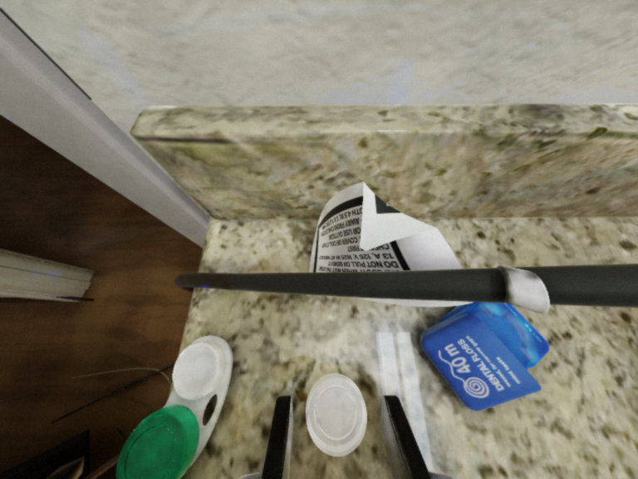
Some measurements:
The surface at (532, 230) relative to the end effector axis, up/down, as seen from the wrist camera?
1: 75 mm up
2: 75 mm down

1

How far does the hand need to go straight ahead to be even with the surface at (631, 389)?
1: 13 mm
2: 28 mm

1

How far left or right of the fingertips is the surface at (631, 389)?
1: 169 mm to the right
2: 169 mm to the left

1

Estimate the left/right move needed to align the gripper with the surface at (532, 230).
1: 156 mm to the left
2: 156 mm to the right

2

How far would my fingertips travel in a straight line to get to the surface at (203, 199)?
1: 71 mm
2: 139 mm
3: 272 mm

2

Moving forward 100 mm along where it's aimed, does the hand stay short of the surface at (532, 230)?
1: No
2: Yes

1

